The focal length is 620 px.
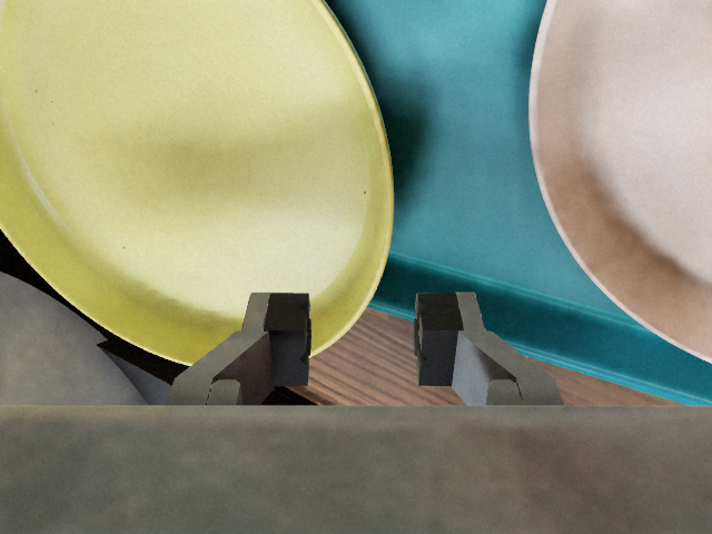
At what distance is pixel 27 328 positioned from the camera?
27.8 centimetres

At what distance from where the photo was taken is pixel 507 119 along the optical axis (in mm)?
191

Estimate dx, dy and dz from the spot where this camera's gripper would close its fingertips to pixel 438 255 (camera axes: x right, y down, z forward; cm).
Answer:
(3.0, -1.6, 7.4)

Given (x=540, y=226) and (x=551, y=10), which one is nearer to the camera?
(x=551, y=10)

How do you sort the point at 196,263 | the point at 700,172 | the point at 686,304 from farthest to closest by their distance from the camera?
the point at 196,263, the point at 686,304, the point at 700,172

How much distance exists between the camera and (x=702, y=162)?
0.570ft

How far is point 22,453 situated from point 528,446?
83mm

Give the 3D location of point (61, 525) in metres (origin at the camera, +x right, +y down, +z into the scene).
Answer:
(-0.043, 0.038, 0.091)

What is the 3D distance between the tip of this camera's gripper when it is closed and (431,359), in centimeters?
2.5

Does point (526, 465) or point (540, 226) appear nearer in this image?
point (526, 465)

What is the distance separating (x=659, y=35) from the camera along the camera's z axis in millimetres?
157

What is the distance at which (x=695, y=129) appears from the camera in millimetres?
169

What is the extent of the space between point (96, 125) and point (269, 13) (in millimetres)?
92

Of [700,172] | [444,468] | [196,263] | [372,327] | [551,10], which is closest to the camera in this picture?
[444,468]

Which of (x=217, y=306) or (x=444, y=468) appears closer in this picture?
(x=444, y=468)

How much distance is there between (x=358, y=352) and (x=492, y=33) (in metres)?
0.167

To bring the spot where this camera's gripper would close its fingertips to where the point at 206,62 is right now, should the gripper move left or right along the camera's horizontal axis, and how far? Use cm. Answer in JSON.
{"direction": "left", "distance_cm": 5.2}

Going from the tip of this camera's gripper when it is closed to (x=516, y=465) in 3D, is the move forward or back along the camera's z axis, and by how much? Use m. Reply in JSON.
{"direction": "back", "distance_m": 0.063}

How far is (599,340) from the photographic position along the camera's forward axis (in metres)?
0.224

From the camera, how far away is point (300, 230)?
0.763ft

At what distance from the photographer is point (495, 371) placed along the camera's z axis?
13.2cm

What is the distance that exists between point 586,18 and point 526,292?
0.103 meters

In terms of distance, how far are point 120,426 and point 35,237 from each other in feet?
0.652

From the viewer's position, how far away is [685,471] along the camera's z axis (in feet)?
0.322

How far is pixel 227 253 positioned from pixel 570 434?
6.92 inches

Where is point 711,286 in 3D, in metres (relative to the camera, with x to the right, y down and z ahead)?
(0.113, 0.006, 0.197)

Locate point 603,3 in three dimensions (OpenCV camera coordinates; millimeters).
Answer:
(63, -67, 157)
